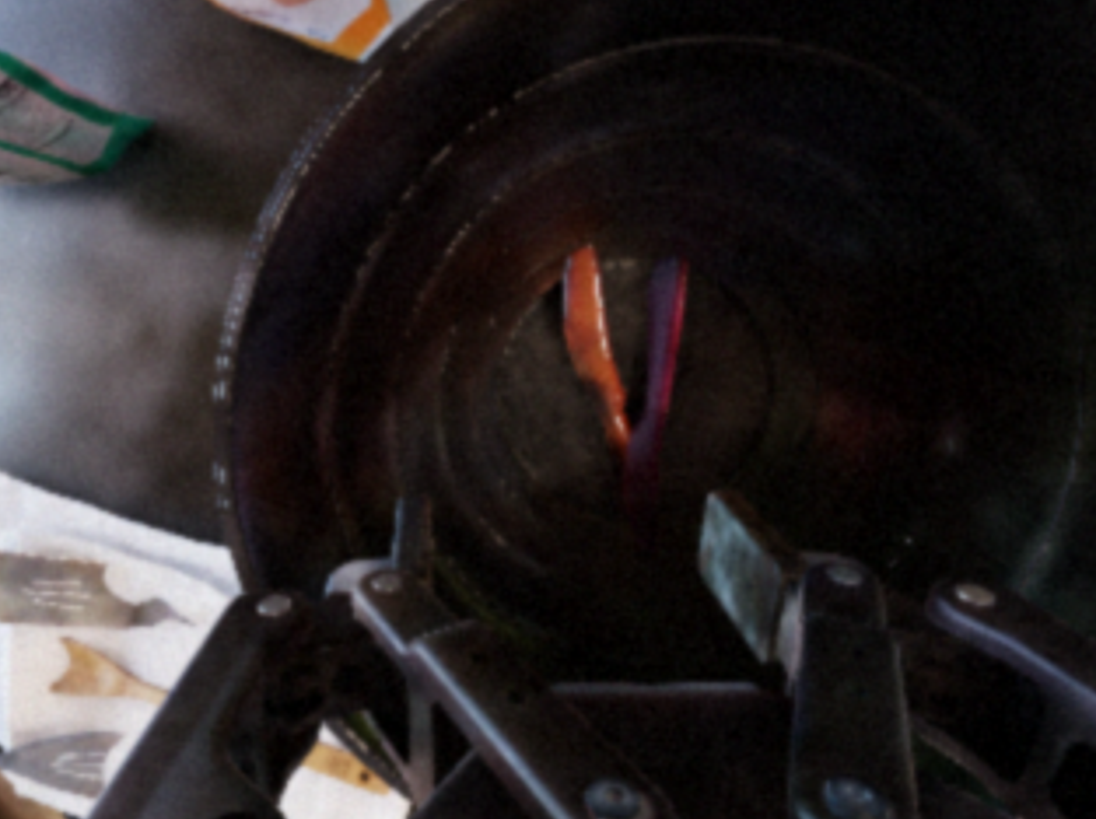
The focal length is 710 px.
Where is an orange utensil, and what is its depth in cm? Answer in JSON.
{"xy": [576, 281], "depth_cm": 41.2}
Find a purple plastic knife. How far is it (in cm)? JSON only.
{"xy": [639, 495], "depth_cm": 42.1}
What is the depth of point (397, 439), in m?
0.321
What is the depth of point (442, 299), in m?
0.332
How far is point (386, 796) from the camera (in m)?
0.511
